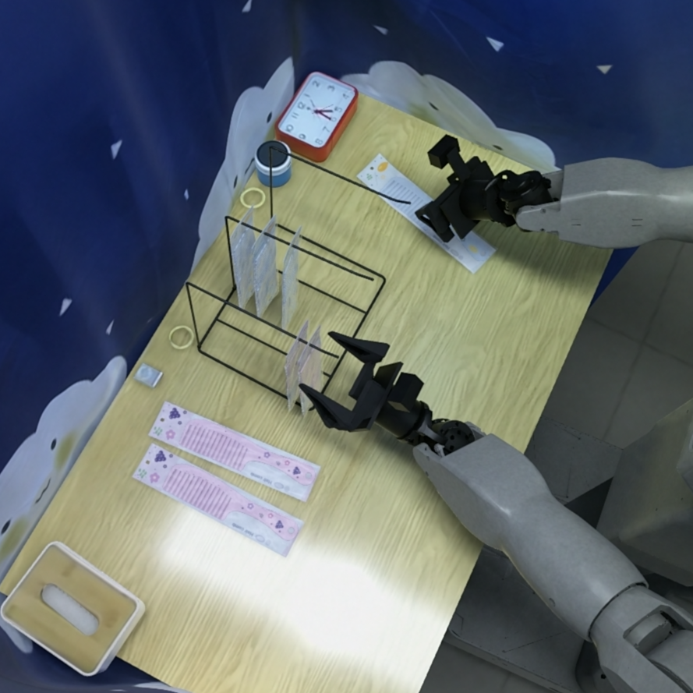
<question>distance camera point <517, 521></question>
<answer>Roughly 104.4 cm.</answer>
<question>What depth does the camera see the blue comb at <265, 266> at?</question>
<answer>Roughly 122.2 cm.</answer>
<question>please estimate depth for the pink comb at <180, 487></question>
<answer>Roughly 129.1 cm.</answer>
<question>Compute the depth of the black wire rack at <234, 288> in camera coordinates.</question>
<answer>Roughly 139.8 cm.</answer>
